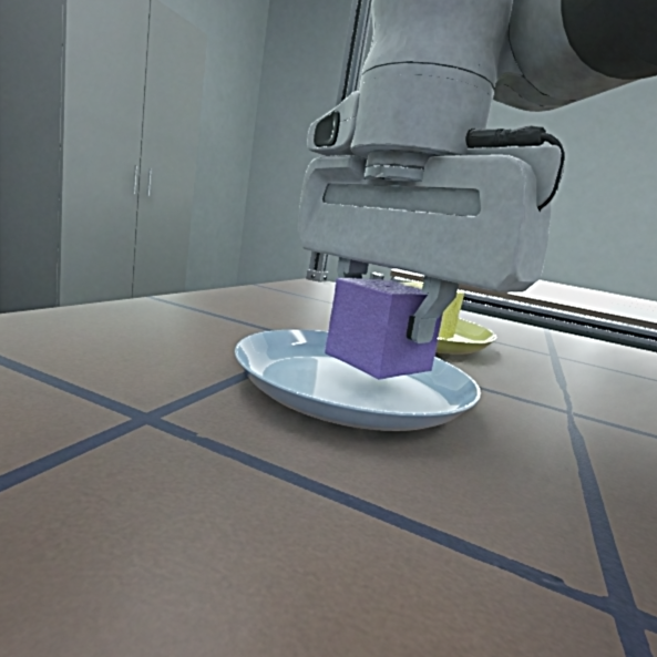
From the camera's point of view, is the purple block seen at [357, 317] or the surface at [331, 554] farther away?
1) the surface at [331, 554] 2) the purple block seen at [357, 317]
2
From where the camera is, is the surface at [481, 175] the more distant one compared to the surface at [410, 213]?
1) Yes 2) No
2
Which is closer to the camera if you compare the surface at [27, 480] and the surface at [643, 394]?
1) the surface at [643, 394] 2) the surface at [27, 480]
2
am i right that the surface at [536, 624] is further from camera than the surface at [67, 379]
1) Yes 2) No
2
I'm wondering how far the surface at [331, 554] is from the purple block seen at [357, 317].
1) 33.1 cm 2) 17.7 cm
2
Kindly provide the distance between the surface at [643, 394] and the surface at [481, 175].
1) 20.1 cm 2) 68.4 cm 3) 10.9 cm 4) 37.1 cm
4
